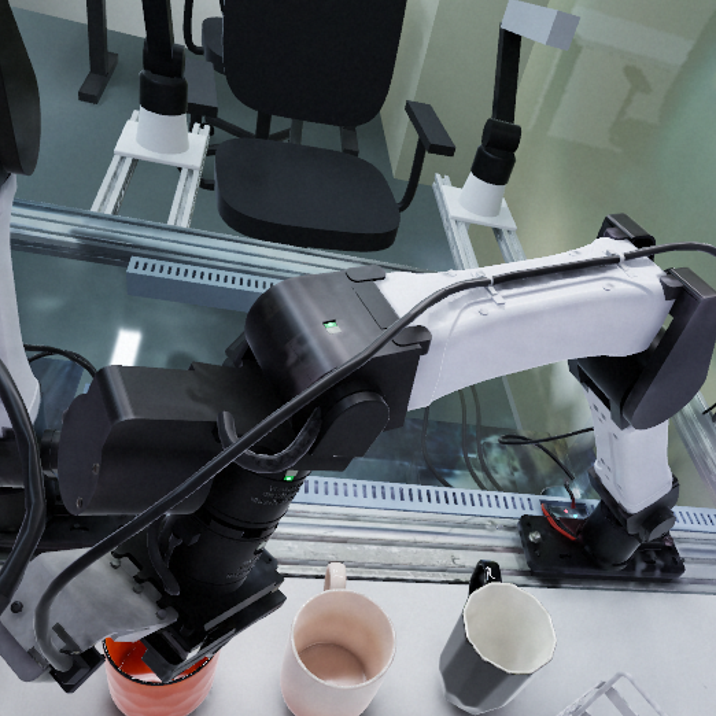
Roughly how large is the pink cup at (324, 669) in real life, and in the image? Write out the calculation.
Real span: about 11.3 cm
Edge pixels: (294, 714), (371, 599)
Span in the image = sqrt((371 - 294)^2 + (714 - 599)^2) = 138 px
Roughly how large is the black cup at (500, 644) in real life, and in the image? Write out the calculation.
Real span: about 12.2 cm
Edge pixels: (473, 714), (522, 589)
Span in the image = sqrt((522 - 473)^2 + (714 - 589)^2) = 134 px
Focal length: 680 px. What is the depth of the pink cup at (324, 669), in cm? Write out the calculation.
Depth = focal length * real span / span in the image = 680 * 11.3 / 138 = 55.7 cm
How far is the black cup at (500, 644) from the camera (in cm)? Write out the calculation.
Depth = focal length * real span / span in the image = 680 * 12.2 / 134 = 61.9 cm
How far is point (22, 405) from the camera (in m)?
0.175
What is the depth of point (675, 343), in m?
0.419
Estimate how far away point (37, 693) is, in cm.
55.1
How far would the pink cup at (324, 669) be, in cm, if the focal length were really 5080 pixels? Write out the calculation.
Depth = focal length * real span / span in the image = 5080 * 11.3 / 138 = 416.0 cm
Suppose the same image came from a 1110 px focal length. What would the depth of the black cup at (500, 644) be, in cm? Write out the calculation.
Depth = focal length * real span / span in the image = 1110 * 12.2 / 134 = 101.1 cm
